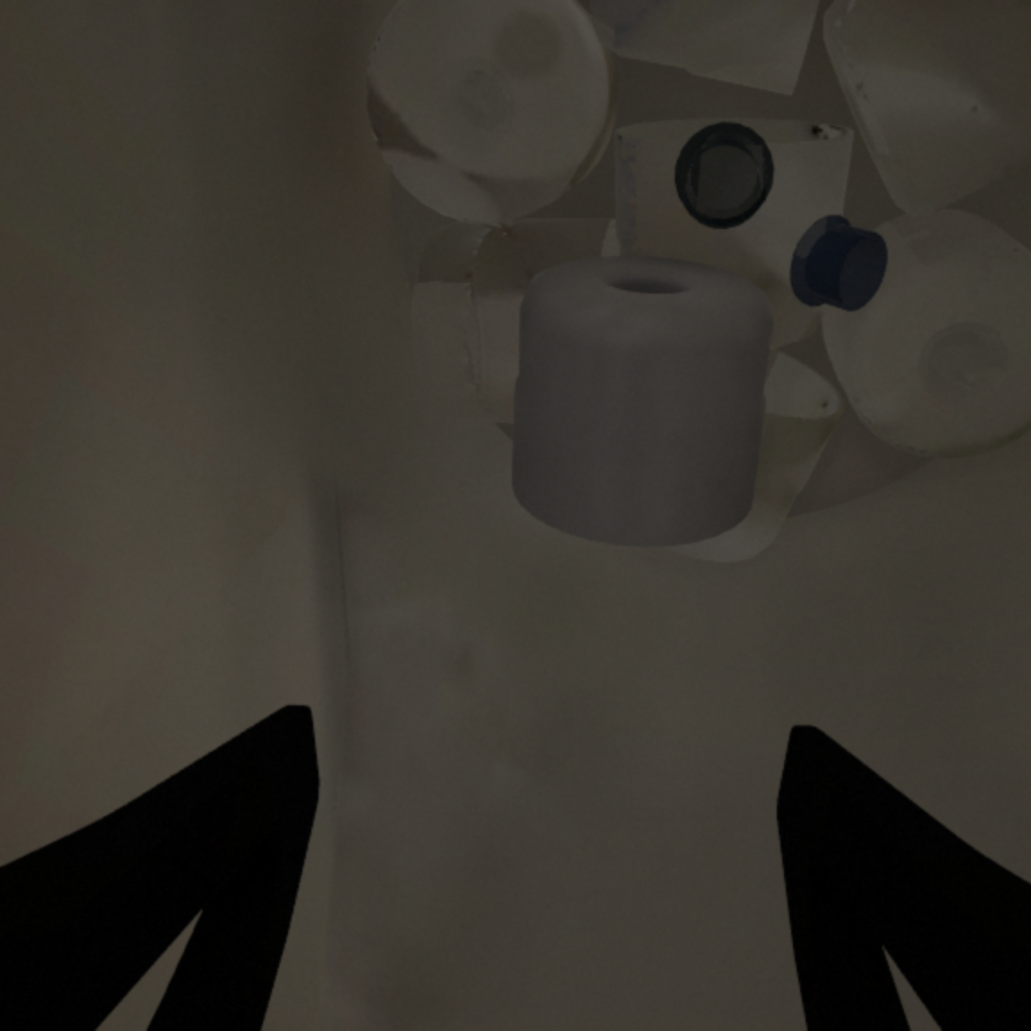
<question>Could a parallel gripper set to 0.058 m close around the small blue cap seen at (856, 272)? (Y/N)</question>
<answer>Y</answer>
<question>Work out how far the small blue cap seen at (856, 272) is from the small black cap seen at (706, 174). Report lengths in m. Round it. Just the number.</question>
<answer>0.05</answer>
